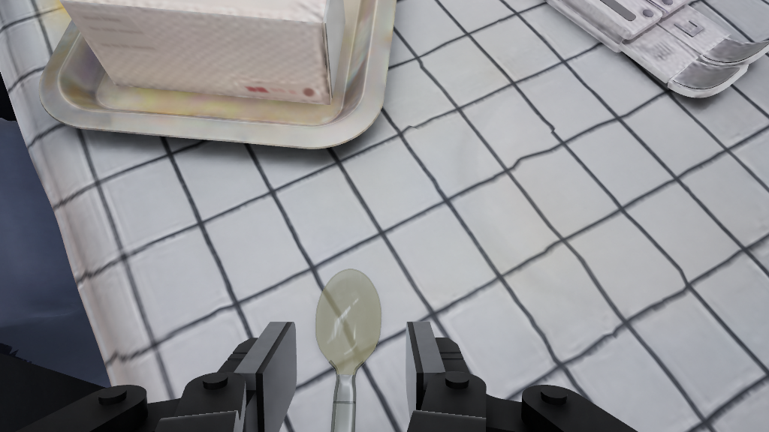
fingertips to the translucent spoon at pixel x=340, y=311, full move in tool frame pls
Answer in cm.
In the end effector's own frame, reaching the translucent spoon at pixel x=340, y=311 takes a move of 1.0 centimetres left, 1.3 centimetres down and 8.2 centimetres forward.
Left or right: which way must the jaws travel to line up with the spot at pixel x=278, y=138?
Should be left.
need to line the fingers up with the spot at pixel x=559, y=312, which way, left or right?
Right, no doubt.
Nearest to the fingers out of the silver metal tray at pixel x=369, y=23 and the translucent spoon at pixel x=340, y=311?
The answer is the translucent spoon.
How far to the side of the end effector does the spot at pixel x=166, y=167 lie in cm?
10.6 centimetres left to line up with the spot at pixel x=166, y=167.
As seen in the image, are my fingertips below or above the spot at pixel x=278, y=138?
The fingertips appear below the spot at pixel x=278, y=138 in the image.
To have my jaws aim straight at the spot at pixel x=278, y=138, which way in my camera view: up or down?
Should be up.
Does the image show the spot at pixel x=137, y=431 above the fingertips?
No.
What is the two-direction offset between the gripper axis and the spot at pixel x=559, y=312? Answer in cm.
The in-plane displacement from the gripper axis to the spot at pixel x=559, y=312 amounts to 9.1 centimetres right and 1.5 centimetres down.
